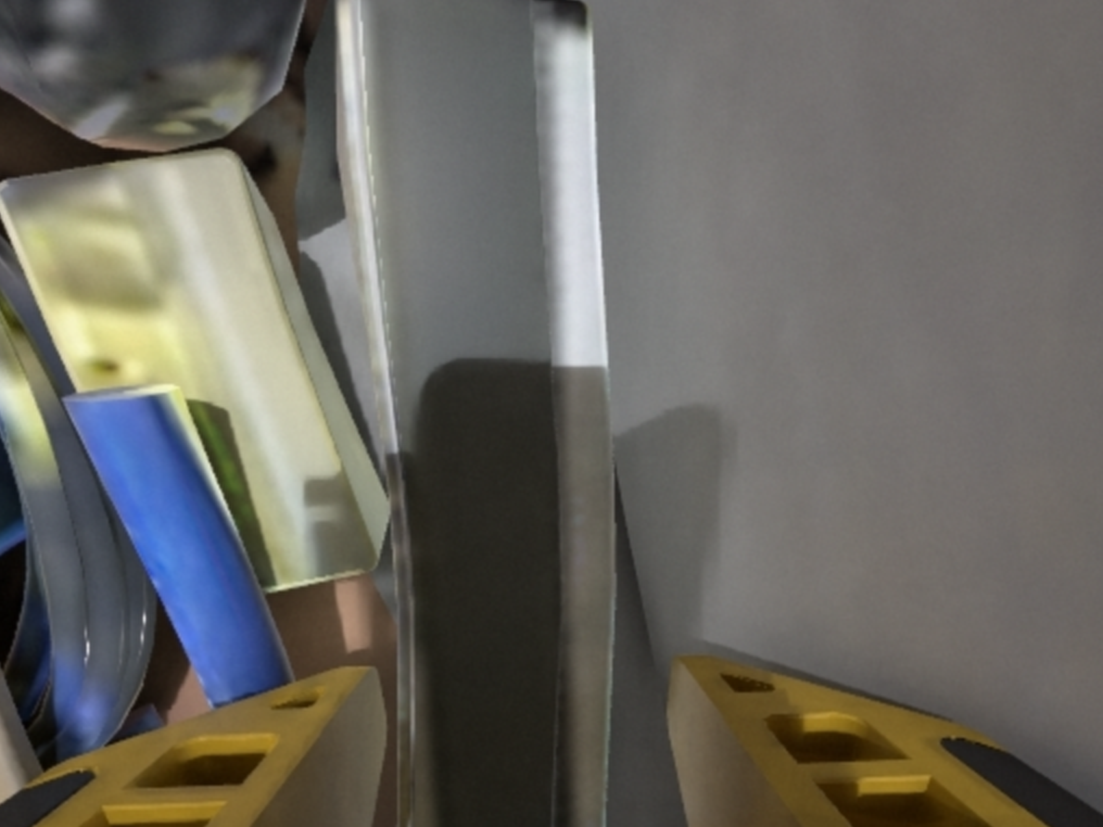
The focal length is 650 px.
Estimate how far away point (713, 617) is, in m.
0.12
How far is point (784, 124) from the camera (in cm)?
7.2
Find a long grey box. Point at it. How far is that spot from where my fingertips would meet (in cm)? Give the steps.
Where the fingertips would meet: pixel (526, 692), depth ≈ 9.6 cm
Long grey box: pixel (446, 131), depth ≈ 7.4 cm
Forward = object depth - fingertip depth = 7.4 - 9.6 = -2.2 cm
Right of the fingertips ≈ -0.9 cm
Down from the fingertips ≈ -7.1 cm
Distance = √(forward² + right² + down²) = √((-2.2)² + (-0.9)² + (-7.1)²) = 7.5 cm
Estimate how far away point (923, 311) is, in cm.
6.2
